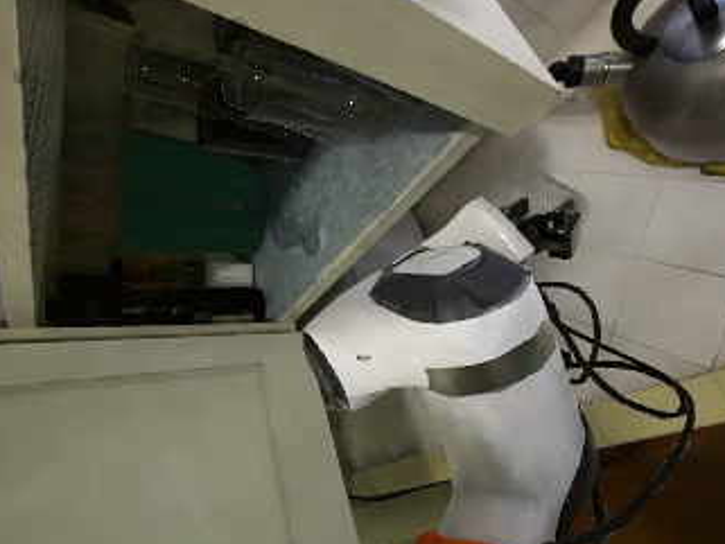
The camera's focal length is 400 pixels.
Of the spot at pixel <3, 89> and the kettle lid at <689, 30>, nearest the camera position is the spot at pixel <3, 89>.
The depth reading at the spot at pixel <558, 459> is 9.5 inches.
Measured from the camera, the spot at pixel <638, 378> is 21.1 inches away.
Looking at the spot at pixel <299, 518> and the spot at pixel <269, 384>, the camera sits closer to the spot at pixel <299, 518>.
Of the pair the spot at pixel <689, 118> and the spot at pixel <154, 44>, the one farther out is the spot at pixel <154, 44>.
